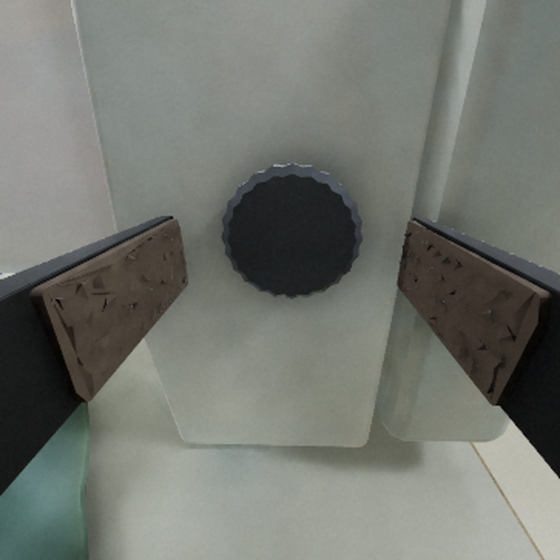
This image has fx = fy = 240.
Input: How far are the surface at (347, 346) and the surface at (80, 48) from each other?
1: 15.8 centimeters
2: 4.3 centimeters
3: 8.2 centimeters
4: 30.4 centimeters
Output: 1
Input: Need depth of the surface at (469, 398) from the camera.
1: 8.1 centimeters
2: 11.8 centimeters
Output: 2
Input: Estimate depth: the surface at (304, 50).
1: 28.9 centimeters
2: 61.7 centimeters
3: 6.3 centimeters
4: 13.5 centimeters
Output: 3
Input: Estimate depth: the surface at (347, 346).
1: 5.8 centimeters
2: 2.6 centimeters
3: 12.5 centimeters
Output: 3
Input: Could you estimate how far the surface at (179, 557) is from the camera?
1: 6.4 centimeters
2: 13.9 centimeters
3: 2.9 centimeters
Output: 2
